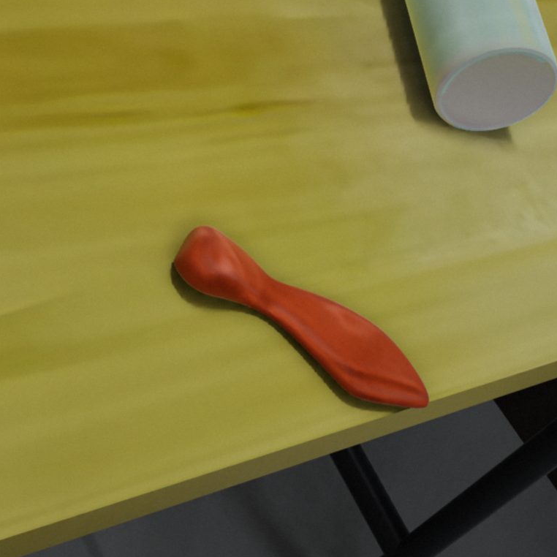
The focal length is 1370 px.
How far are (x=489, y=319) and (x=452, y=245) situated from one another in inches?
1.21

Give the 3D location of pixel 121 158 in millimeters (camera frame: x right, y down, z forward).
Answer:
(-50, -38, 433)

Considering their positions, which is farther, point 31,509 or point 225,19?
point 225,19

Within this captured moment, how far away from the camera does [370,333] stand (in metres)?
0.432

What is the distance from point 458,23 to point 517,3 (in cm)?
2.4

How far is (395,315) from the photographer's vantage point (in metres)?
0.452

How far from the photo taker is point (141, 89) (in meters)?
0.455

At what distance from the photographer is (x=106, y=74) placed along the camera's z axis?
451 millimetres

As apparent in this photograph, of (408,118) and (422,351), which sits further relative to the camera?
(408,118)

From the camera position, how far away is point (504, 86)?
511 millimetres

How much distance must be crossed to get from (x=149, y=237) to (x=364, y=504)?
831 mm

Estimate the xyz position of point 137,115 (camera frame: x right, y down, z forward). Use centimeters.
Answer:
(-4.6, -5.4, 44.7)

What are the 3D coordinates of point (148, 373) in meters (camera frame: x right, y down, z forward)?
(-0.037, 0.027, 0.390)

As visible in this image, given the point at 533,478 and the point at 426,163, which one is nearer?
the point at 426,163

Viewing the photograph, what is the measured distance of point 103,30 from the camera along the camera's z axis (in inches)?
18.21

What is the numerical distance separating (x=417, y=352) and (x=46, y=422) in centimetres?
13.6

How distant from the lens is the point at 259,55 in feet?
1.623

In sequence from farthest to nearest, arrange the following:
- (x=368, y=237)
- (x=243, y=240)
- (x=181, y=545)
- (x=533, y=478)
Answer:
(x=181, y=545)
(x=533, y=478)
(x=368, y=237)
(x=243, y=240)

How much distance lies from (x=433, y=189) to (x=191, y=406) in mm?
152

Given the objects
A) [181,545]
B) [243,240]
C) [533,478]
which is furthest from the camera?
[181,545]

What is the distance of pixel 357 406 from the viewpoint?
0.421m

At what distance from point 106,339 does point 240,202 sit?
3.16 inches

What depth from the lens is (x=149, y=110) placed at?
1.480 ft
